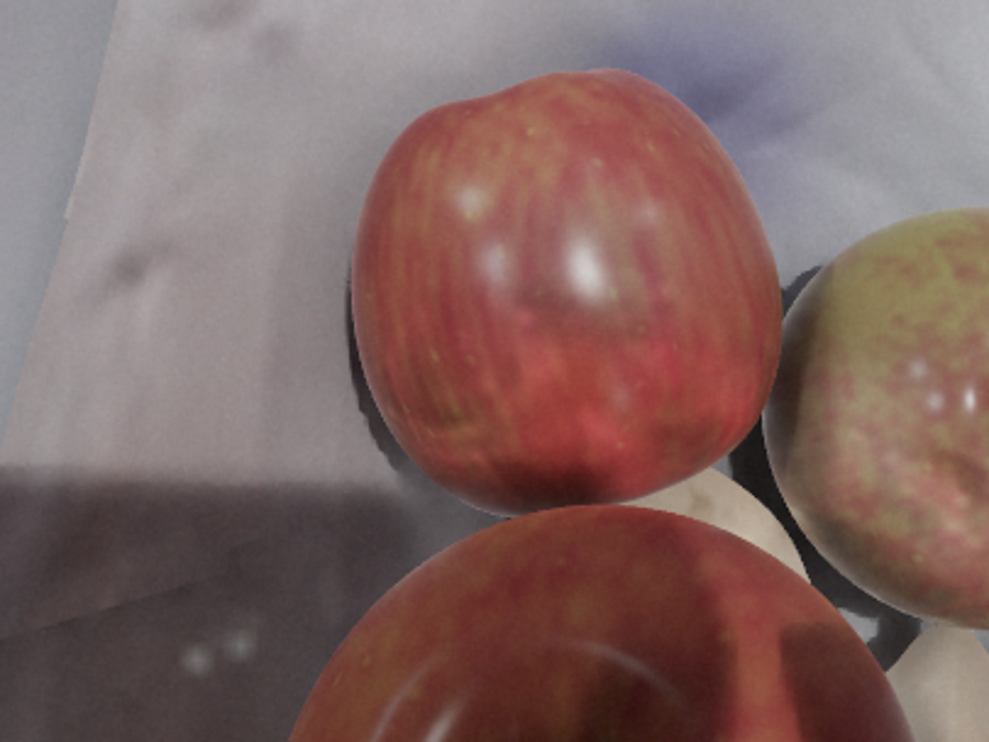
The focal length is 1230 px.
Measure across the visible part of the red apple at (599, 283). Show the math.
Real size ≈ 7.0 cm
Opposite edges: (359, 354), (766, 235)
Size in the image = √((766 - 359)² + (354 - 235)²) = 424 px
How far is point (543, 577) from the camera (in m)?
0.144
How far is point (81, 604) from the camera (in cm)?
18.2
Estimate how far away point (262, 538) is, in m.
0.215
